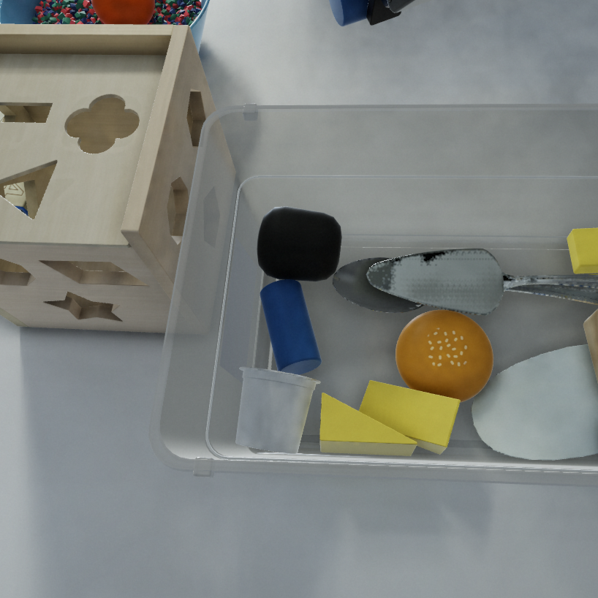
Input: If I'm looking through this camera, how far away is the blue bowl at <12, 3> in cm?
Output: 46.6
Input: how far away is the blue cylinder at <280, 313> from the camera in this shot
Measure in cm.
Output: 35.7
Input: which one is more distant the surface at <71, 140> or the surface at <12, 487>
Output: surface at <12, 487>
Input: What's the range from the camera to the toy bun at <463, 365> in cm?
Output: 34.1
